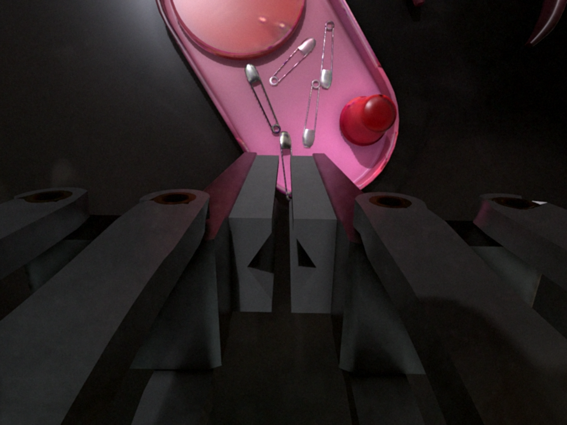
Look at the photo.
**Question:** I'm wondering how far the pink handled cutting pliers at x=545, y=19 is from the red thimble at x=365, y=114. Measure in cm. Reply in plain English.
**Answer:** It's about 9.5 centimetres.

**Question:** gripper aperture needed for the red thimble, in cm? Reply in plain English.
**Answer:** About 2.4 centimetres, judging by the image.

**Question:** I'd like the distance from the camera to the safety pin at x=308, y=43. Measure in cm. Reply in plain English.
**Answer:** 14.3 centimetres or so.

